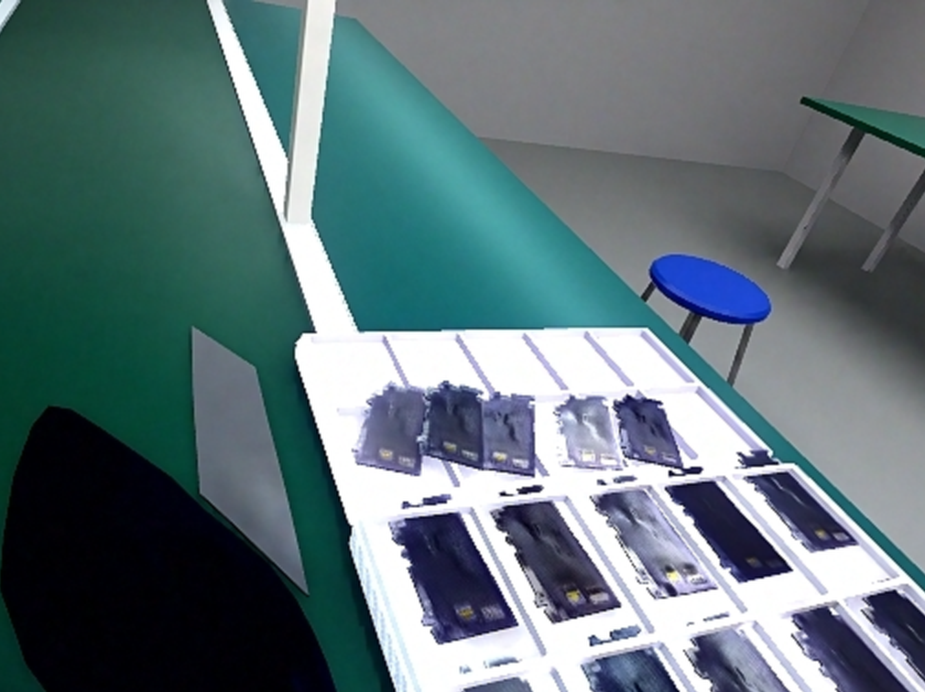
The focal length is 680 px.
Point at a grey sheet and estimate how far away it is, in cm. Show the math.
Location: (255, 487)
Edge pixels: (198, 474), (276, 455)
Span in the image = √((276 − 198)² + (474 − 455)²) = 80 px
Actual span ≈ 6.1 cm
Depth = focal length × actual span / span in the image = 680 × 6.1 / 80 = 51.9 cm
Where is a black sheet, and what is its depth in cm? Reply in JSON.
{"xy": [240, 656], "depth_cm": 40.0}
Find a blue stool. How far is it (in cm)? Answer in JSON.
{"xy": [724, 297], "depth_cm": 171.4}
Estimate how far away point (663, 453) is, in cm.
59.5
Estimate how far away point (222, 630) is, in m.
0.41
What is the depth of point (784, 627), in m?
0.47
